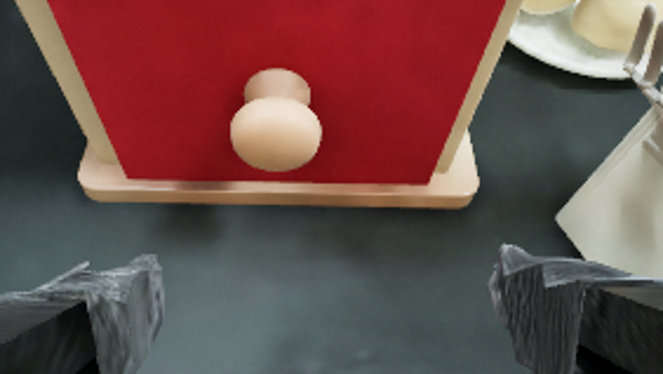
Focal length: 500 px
The lateral move that lines the hand up with the toy fork is 9 cm to the right.
The lateral move that lines the hand up with pixel 22,170 is 11 cm to the left.
In the camera picture, the jaws need to travel toward the toy fork by going up.
In the pointing direction, the distance still to close between the jaws and the toy fork is 4 cm.
The camera sees pixel 22,170 at a depth of 20 cm.
